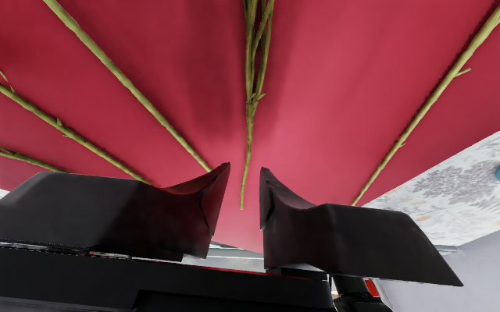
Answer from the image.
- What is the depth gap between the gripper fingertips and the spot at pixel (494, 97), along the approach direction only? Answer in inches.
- Roughly 2.8 in.
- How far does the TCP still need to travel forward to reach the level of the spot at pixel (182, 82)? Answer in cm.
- 4.9 cm more.
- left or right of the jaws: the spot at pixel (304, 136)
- That's right.
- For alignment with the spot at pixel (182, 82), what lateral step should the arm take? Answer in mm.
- Probably 60 mm to the left.
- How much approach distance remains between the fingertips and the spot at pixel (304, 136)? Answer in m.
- Close to 0.046 m.
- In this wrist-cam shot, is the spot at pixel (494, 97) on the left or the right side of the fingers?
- Pretty sure it's right.
